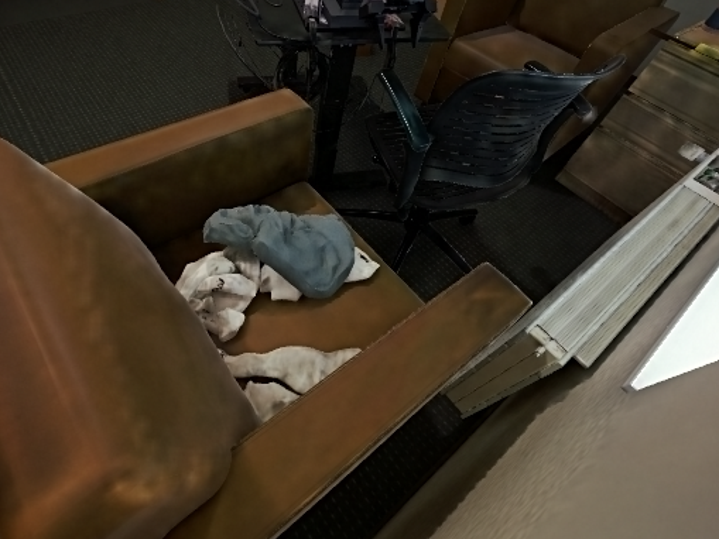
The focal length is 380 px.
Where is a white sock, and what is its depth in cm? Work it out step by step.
Location: (281, 287)
Edges: (260, 275), (291, 300)
Apparent size = √((291 − 260)² + (300 − 275)²) = 40 px
Actual size ≈ 9.5 cm
Distance from the camera = focal length × actual size / apparent size = 380 × 9.5 / 40 = 90.2 cm
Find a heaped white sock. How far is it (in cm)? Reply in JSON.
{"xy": [225, 265], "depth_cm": 86.6}
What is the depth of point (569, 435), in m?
0.546
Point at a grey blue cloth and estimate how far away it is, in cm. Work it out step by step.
Location: (324, 241)
Edges: (232, 208), (350, 270)
Apparent size = √((350 − 232)² + (270 − 208)²) = 133 px
Actual size ≈ 31.4 cm
Distance from the camera = focal length × actual size / apparent size = 380 × 31.4 / 133 = 89.7 cm
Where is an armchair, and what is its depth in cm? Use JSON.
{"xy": [44, 261], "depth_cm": 43.9}
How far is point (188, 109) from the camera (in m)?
2.007
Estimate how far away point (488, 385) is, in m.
0.905
